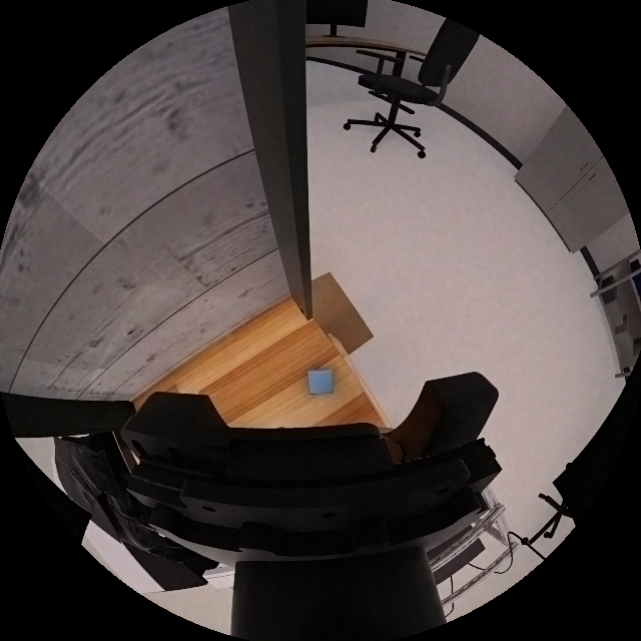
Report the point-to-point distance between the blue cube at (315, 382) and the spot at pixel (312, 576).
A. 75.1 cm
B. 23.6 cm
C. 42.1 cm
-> B.
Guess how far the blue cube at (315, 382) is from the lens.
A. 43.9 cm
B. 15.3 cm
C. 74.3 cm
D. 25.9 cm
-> D.
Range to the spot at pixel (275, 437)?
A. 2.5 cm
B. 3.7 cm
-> B.
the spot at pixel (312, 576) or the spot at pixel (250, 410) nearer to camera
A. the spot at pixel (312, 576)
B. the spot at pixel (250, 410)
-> A.
